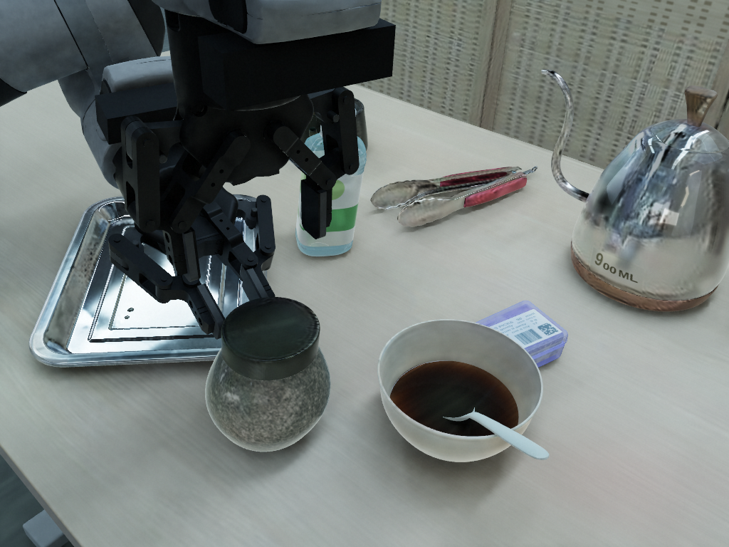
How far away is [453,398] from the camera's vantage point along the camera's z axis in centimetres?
50.0

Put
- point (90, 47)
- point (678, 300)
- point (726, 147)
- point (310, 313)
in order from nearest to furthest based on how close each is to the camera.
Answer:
1. point (310, 313)
2. point (90, 47)
3. point (726, 147)
4. point (678, 300)

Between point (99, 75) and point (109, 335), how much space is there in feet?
0.707

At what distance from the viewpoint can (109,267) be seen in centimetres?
64.4

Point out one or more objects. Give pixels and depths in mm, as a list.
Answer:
- coffee bowl (462, 361): 531 mm
- silver kettle (620, 249): 607 mm
- white spoon (509, 437): 412 mm

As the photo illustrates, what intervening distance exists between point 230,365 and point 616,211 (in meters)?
0.378

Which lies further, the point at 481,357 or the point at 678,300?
the point at 678,300

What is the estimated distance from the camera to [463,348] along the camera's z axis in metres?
0.529

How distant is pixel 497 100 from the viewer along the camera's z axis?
1.516 meters

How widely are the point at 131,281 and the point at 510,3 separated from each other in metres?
1.091

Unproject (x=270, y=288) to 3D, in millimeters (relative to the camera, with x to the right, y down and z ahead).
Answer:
(-72, 12, 501)

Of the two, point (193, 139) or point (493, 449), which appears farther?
point (493, 449)

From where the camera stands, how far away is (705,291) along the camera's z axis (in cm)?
61.5

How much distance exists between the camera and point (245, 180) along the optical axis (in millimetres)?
394

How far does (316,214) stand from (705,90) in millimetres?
372

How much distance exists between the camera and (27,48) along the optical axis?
473mm

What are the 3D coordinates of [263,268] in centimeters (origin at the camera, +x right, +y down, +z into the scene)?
(-8.0, -0.4, 52.3)

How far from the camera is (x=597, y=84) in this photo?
134.1cm
